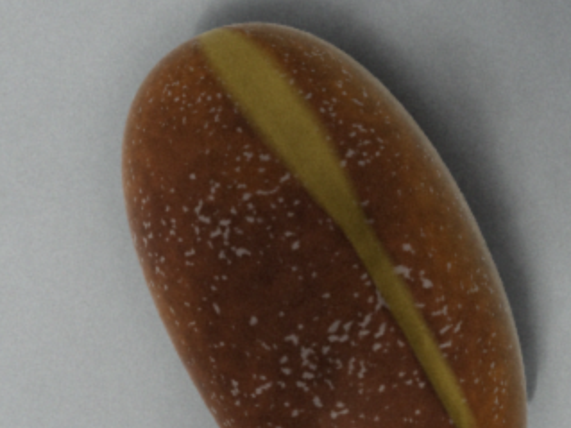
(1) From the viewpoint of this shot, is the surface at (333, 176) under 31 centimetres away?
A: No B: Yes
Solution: B: Yes
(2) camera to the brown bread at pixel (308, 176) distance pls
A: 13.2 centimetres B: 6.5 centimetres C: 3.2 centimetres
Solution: A: 13.2 centimetres
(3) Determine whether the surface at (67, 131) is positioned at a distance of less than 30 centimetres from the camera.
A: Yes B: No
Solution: A: Yes
